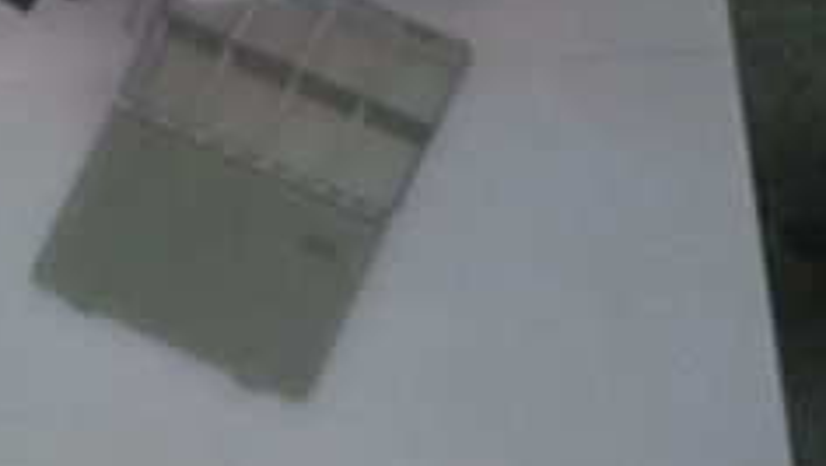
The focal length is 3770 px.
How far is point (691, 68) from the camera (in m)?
2.488
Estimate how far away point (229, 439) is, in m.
2.398
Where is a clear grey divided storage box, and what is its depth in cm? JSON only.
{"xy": [257, 236], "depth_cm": 242.9}
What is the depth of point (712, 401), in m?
2.403
